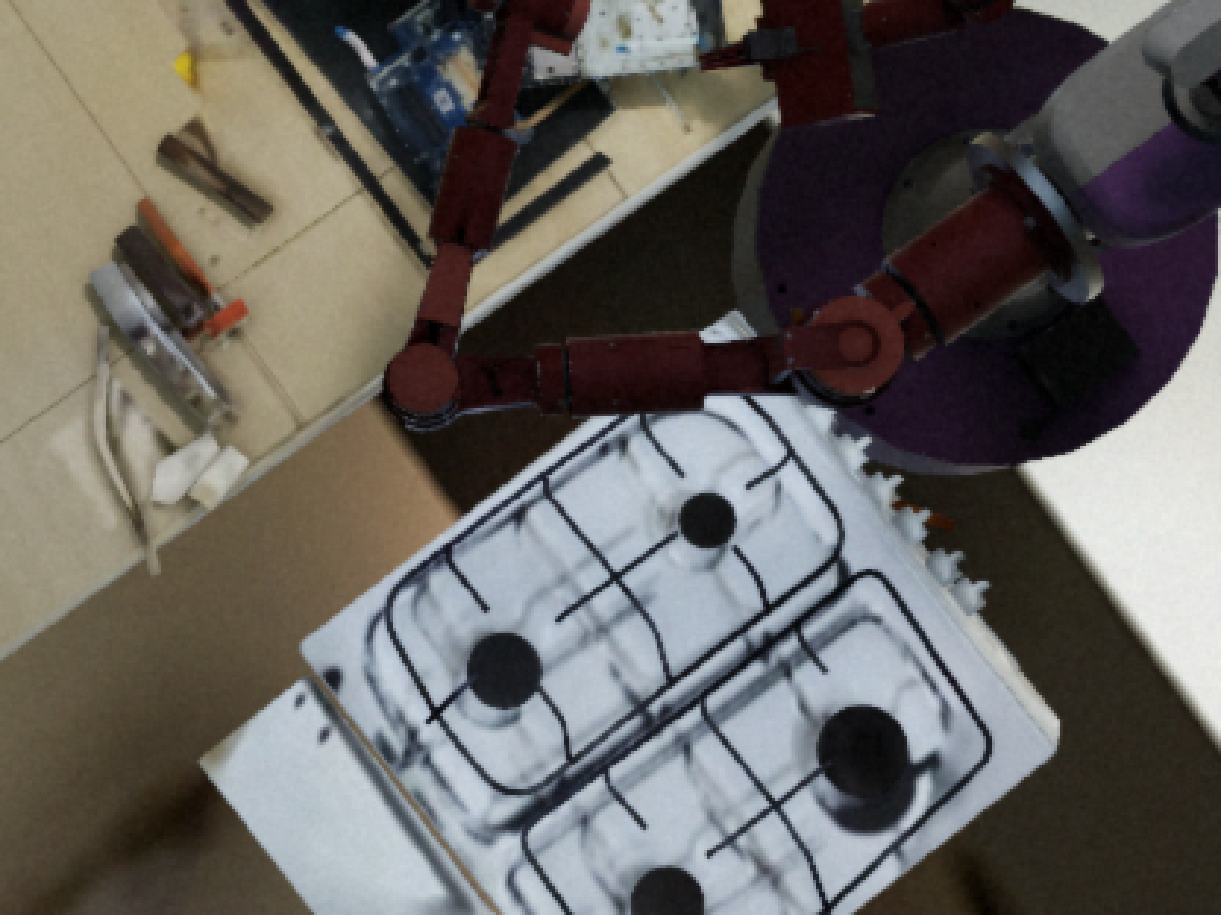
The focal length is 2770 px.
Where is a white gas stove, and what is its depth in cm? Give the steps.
Position in the image: (380, 678)
Endpoints: (464, 866), (924, 510)
Size in pixels = √((924 - 464)² + (866 - 510)²) = 582 px
Actual size ≈ 59.8 cm
Distance from the camera = focal length × actual size / size in pixels = 2770 × 59.8 / 582 = 284.6 cm
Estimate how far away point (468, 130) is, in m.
2.461
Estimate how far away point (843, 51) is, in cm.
258.1
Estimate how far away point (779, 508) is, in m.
2.826
